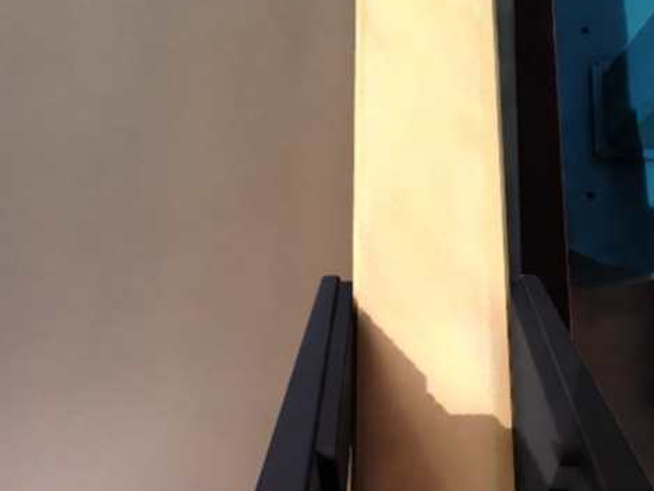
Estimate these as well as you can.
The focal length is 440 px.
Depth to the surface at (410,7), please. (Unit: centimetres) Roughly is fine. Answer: 10 cm.
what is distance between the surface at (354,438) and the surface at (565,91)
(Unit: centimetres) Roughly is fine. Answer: 81 cm
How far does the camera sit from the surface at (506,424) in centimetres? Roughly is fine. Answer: That's 8 cm.
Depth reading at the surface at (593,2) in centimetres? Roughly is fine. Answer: Estimated at 75 cm.
